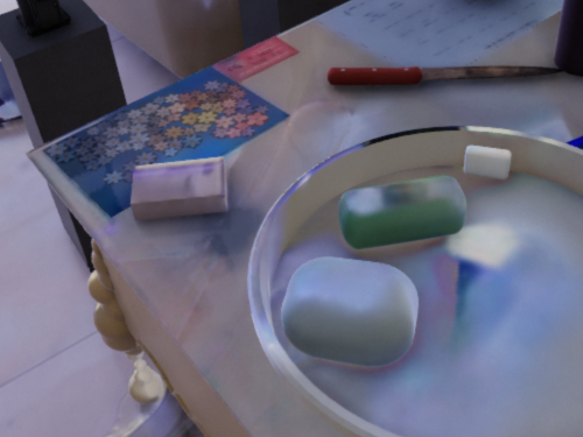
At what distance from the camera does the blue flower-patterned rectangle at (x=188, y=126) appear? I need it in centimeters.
85.8 cm
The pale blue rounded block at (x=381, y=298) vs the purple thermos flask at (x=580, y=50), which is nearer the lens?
the pale blue rounded block
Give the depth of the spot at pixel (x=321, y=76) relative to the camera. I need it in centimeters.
90.8 cm
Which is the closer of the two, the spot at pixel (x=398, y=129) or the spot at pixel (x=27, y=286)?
the spot at pixel (x=398, y=129)
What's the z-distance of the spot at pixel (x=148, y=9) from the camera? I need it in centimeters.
153.9 cm
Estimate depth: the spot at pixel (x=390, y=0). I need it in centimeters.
101.8 cm
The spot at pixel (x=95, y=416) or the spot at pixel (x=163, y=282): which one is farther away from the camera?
the spot at pixel (x=95, y=416)
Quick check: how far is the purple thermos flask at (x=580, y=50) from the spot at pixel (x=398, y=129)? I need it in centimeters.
21.0 cm
